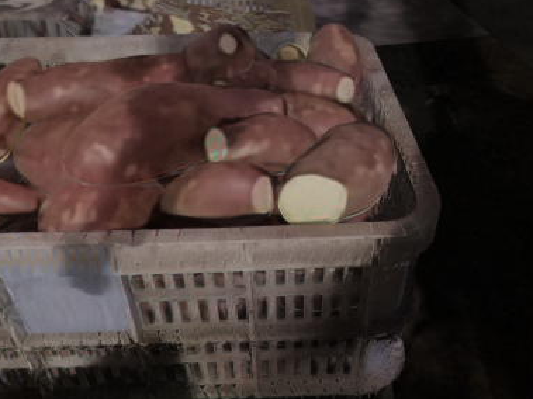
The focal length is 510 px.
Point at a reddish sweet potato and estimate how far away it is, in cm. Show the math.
Pixel: (187, 122)
Opposite edges: (161, 82), (184, 171)
Span in pixels = √((184 - 161)² + (171 - 82)²) = 92 px
Real span ≈ 6.9 cm
Depth = focal length × real span / span in pixels = 510 × 6.9 / 92 = 38.2 cm
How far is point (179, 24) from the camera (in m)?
0.89
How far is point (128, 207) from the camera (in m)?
0.37
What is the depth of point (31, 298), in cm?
37.0
